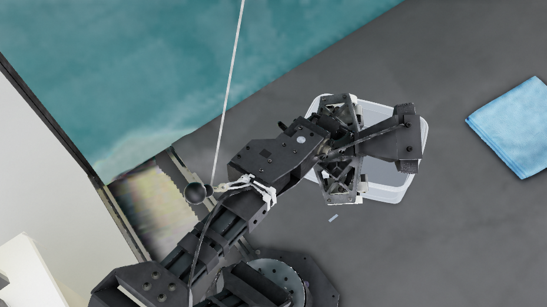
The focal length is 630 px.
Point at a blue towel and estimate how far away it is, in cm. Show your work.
Location: (519, 135)
Endpoints: (501, 95), (544, 168)
Span in the image = √((544 − 501)² + (168 − 95)²) = 85 px
Physical span ≈ 15.6 cm
Depth = focal length × physical span ÷ span in the image = 630 × 15.6 ÷ 85 = 115.6 cm
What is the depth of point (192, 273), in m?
0.634
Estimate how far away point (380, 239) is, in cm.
104.9
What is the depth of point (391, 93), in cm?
117.0
